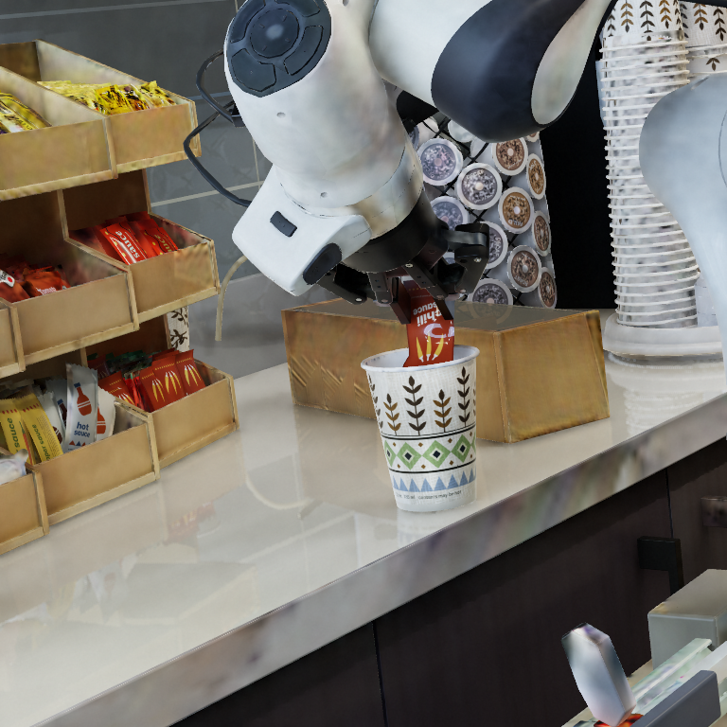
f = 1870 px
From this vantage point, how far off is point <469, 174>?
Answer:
2.02 m
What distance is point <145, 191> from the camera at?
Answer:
1.75 m
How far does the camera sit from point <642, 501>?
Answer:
1.60 m
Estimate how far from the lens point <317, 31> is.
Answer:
1.08 m
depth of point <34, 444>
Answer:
1.52 m
